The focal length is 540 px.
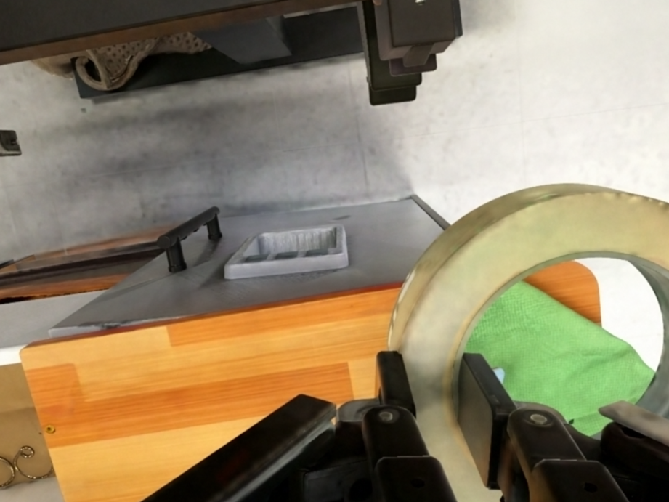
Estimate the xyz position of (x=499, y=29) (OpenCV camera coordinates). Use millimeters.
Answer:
(263, -353, 863)

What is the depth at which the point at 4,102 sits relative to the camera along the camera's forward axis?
0.905 meters

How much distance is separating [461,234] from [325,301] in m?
0.211

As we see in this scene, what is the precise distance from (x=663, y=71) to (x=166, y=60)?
0.791 meters

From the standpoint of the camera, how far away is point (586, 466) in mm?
97

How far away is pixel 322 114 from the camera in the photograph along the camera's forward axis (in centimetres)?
89.7

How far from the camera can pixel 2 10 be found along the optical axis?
0.605 feet

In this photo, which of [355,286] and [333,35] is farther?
[333,35]

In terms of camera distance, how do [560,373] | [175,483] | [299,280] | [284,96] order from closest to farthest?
[175,483]
[560,373]
[299,280]
[284,96]

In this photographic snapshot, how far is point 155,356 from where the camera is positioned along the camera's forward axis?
1.233ft

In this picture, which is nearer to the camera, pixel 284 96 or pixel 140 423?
pixel 140 423

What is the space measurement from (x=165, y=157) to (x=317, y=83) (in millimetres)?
282

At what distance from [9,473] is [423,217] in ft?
1.692

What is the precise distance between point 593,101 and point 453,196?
27.0 cm

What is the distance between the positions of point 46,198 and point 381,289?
0.786m

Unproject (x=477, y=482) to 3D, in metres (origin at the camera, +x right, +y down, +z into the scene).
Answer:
(0.045, 0.073, 0.171)

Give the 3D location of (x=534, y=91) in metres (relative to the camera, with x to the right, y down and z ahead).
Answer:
(0.327, -0.260, 0.882)

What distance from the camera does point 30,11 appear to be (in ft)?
0.604

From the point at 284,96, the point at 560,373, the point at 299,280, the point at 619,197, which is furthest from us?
the point at 284,96

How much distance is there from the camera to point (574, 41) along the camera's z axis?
2.836 ft

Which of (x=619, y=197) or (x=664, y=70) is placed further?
(x=664, y=70)

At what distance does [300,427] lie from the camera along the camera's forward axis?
10.8 cm

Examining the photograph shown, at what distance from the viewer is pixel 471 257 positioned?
0.154m
